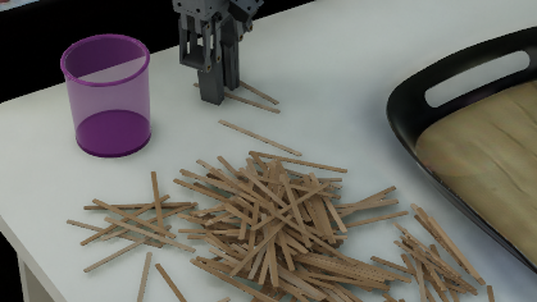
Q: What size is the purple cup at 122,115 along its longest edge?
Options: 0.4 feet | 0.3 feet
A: 0.4 feet
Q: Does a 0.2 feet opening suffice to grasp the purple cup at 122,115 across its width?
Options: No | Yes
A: No
